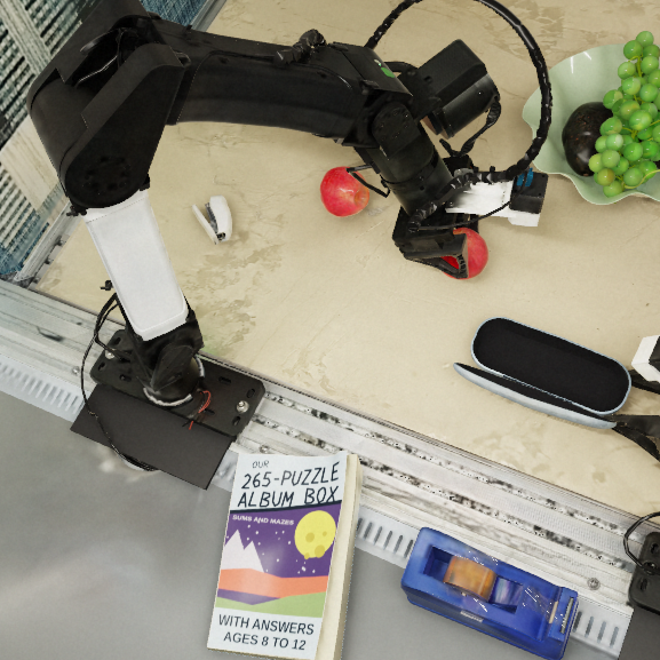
Give me the direct distance from the blue case at pixel (567, 381) to the spot at pixel (604, 360). Use m. No need to be exact. Answer in JSON. -> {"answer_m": 0.04}
distance from the book at pixel (305, 498) to the spot at pixel (302, 454) in m? No need to be exact. Answer in JSON. -> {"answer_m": 0.06}
How far is the blue case at pixel (567, 381) from me, looking through this camera in m? No need to be exact. Answer in JSON. -> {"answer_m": 0.86}
The spot at pixel (272, 400) and the spot at pixel (477, 212): distance in m? No need to be exact. Answer in JSON. -> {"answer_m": 0.30}
What distance is the book at pixel (305, 498) from the camera at in m? No need to be exact. Answer in JSON. -> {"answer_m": 0.82}
Estimate the camera's range to the spot at pixel (604, 360). Use m. No need to be exact. Answer in JSON. -> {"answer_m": 0.85}
